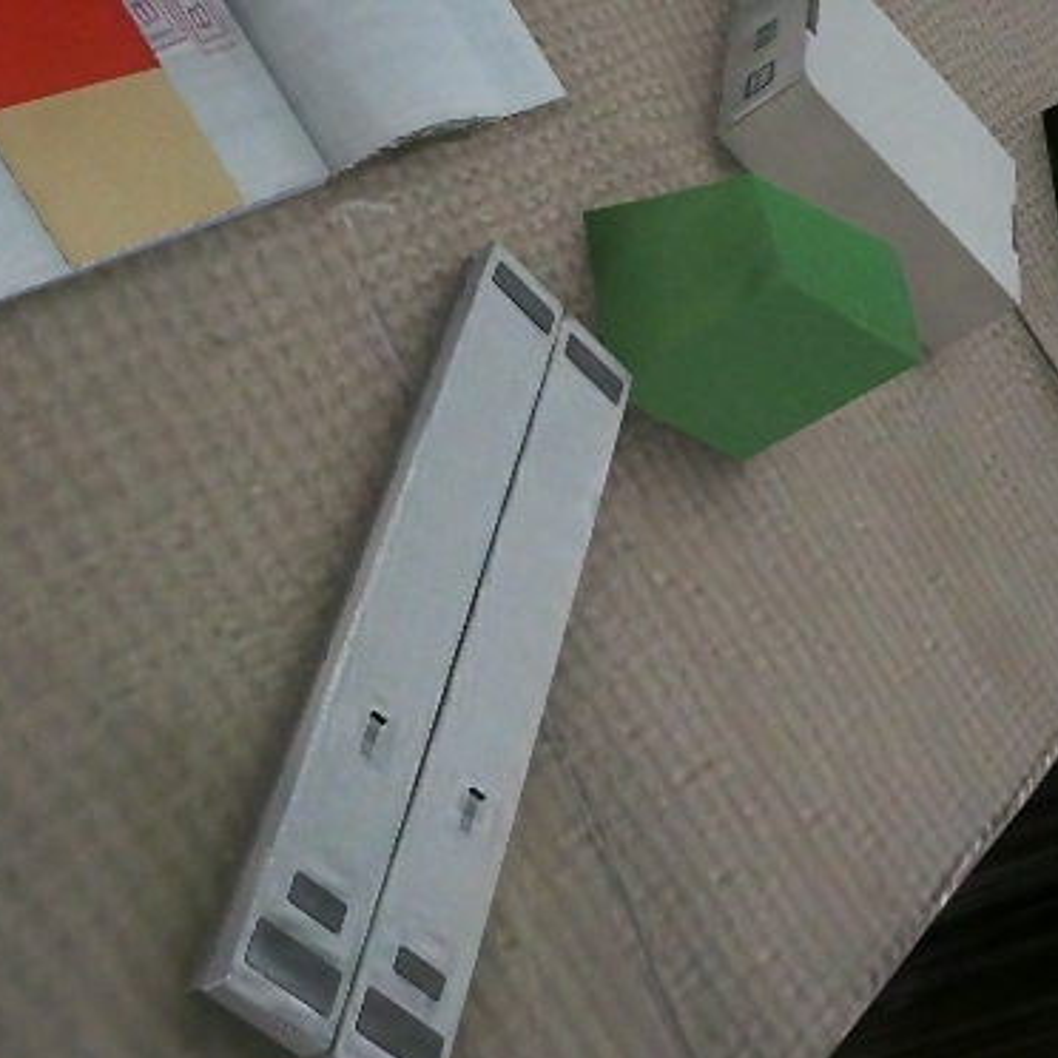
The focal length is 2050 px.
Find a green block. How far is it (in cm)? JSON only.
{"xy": [732, 271], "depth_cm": 59.0}
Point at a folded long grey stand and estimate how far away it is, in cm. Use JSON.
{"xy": [473, 516], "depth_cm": 51.8}
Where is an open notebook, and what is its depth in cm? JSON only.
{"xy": [442, 72], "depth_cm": 58.0}
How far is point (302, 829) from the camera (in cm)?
43.3
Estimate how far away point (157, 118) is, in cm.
50.2
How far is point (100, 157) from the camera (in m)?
0.482
